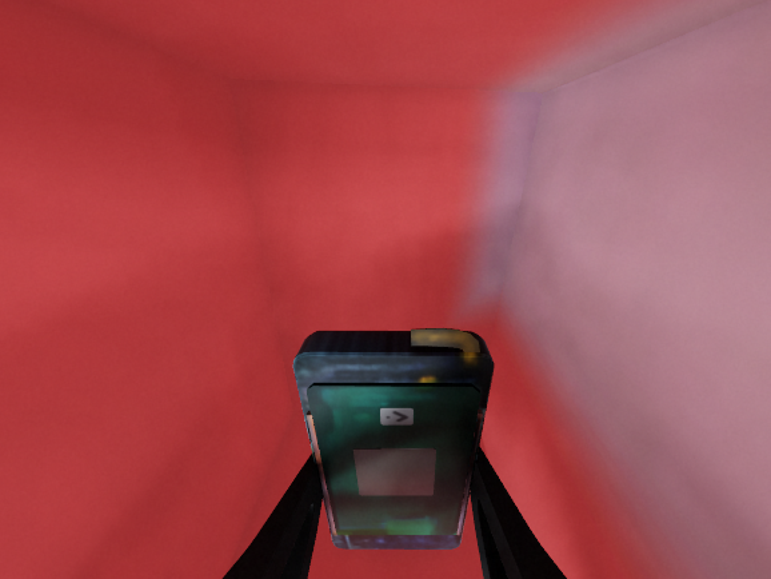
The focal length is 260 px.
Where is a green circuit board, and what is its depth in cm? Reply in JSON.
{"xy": [414, 399], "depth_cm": 7.3}
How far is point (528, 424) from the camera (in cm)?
11.6
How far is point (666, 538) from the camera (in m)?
0.057
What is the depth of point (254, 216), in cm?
13.0
